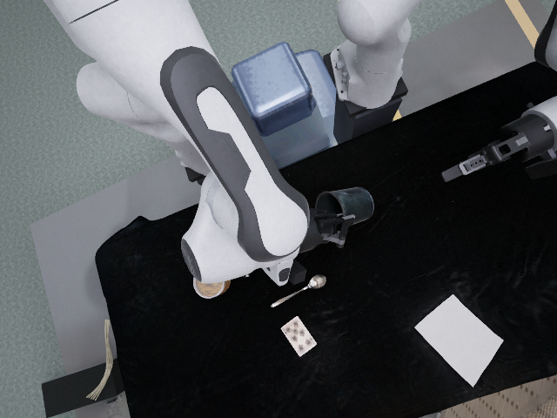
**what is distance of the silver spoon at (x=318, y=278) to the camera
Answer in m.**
0.810 meters

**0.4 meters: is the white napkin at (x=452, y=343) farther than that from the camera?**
Yes

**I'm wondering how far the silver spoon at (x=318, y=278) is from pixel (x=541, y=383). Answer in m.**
0.714 meters

